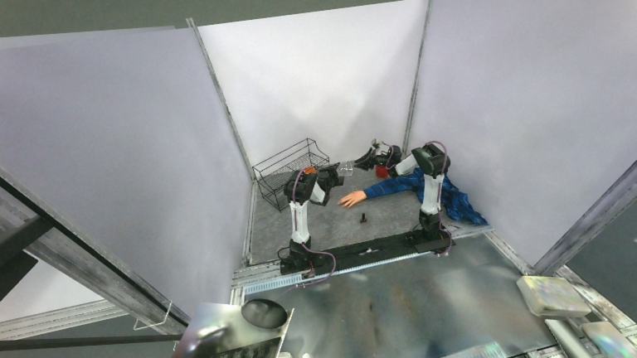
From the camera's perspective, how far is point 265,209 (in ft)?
4.241

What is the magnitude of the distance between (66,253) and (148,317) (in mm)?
251

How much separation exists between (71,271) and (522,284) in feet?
4.192

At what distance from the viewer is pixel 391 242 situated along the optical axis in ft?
3.356

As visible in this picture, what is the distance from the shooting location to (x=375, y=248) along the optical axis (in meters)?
1.008

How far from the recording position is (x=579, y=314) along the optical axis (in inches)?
27.74

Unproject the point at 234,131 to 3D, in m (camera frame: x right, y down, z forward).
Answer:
(-0.518, -0.293, 1.319)

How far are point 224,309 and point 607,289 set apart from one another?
1.302 meters

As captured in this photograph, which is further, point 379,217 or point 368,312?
point 379,217

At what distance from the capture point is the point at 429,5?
3.675 feet

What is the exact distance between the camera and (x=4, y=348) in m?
0.255

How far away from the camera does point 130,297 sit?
18.13 inches

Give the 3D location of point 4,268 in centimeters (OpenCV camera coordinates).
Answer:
(-42.9, 12.3, 29.3)

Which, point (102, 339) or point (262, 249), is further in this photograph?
point (262, 249)

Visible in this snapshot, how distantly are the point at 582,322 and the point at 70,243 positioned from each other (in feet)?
4.577

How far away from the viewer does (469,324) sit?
2.418 feet

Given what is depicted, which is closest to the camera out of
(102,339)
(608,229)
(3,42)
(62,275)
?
(102,339)
